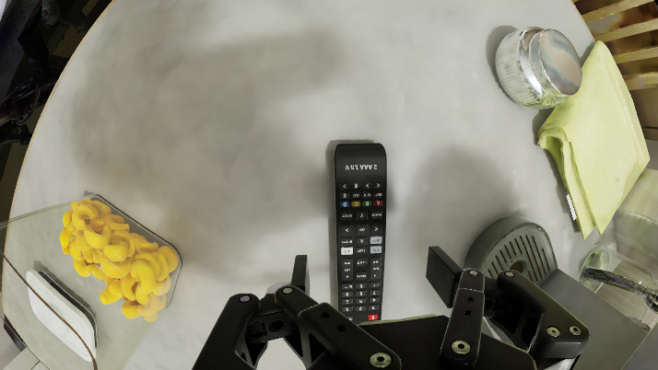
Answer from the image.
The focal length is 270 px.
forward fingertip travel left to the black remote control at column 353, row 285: 54 mm
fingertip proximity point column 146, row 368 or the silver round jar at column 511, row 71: the silver round jar at column 511, row 71
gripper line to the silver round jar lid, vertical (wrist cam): up: 162 mm
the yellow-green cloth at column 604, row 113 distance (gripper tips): 327 mm
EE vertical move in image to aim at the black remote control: down
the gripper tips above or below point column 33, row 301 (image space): above
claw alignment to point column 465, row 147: right: 104 mm and up: 72 mm
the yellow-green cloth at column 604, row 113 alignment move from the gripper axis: right: 292 mm and up: 139 mm
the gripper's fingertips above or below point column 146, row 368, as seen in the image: above
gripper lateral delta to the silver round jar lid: right: 156 mm
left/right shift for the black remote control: left: 2 mm
